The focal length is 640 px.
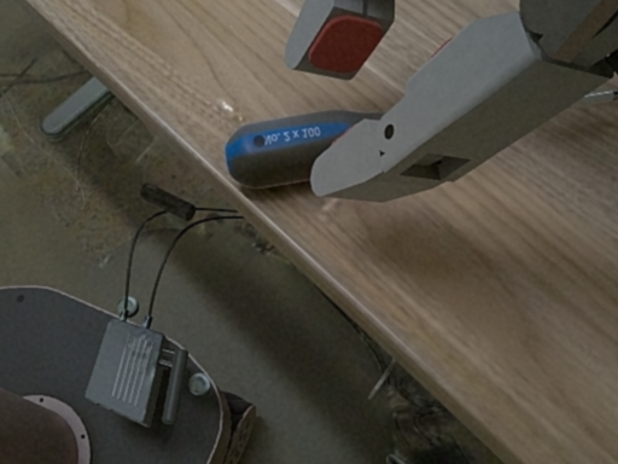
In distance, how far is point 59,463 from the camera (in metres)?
0.805

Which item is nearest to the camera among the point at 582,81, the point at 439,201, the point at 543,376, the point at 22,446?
the point at 582,81

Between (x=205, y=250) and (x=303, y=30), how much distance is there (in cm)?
100.2

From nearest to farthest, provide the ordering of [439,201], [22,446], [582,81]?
1. [582,81]
2. [439,201]
3. [22,446]

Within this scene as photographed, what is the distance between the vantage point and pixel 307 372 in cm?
117.3

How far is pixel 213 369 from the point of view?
1.179 meters

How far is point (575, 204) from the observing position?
334 millimetres

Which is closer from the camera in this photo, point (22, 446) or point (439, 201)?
point (439, 201)

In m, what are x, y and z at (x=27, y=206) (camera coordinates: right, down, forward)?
(-0.623, -0.058, 1.342)

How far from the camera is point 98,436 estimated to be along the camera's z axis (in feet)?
2.929

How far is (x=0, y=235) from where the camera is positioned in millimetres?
1313

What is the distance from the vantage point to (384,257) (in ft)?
1.066

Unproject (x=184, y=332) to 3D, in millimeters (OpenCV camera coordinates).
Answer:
(-244, 196, 1210)

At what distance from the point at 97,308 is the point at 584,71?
2.934ft

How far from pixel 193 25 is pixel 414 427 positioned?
0.906 meters

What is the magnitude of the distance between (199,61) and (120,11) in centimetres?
7.1

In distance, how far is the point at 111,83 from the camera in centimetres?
38.7

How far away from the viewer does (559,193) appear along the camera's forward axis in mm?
337

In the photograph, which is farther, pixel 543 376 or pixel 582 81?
pixel 543 376

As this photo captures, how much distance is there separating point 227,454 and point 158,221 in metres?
0.536

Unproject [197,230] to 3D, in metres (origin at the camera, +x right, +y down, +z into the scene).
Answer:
(-0.234, -0.003, 1.304)

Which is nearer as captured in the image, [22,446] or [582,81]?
[582,81]

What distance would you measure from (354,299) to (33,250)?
1.153m
